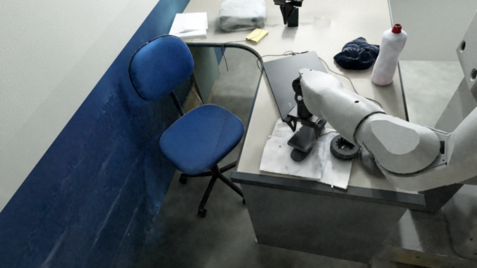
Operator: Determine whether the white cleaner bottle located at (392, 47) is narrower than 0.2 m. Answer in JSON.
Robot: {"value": true}
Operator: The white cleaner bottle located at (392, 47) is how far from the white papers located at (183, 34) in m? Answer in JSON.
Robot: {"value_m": 1.08}
